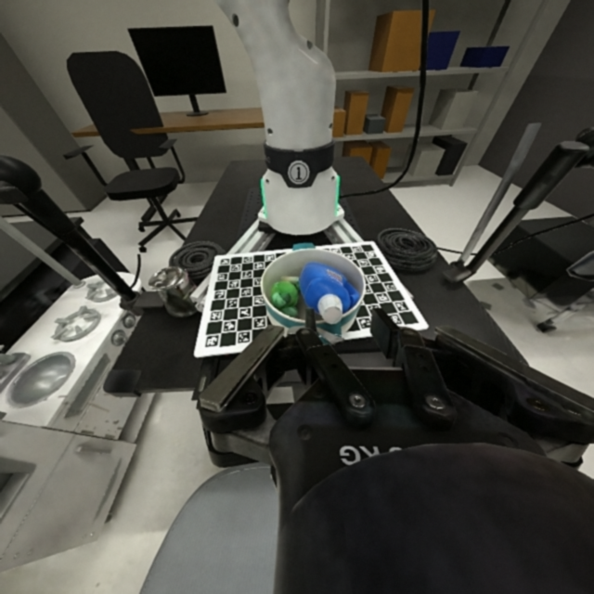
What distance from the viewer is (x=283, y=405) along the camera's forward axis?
0.885 m

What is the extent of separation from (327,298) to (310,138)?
10.10 inches

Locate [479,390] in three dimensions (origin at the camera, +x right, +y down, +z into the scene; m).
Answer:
(0.086, 0.044, 0.097)

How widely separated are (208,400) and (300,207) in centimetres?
37.0

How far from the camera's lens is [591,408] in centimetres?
6.6

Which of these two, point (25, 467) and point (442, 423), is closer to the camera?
point (442, 423)

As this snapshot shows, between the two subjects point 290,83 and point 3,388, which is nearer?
point 290,83

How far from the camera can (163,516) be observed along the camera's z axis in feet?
2.463

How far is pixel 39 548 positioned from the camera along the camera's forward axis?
52.4 centimetres

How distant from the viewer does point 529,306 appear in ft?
4.287

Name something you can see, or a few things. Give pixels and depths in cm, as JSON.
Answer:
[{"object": "shiny metal container", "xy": [174, 298], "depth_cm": 32.9}, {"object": "blue bottle", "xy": [324, 283], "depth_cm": 21.8}]

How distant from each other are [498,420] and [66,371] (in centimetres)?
106.2

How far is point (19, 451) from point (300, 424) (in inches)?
33.23

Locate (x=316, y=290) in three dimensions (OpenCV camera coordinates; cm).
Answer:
(2.1, -0.6, 21.7)

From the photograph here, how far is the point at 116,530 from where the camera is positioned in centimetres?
73.2

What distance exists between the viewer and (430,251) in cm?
43.7

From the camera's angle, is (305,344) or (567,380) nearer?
(305,344)

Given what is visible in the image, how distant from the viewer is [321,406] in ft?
0.248
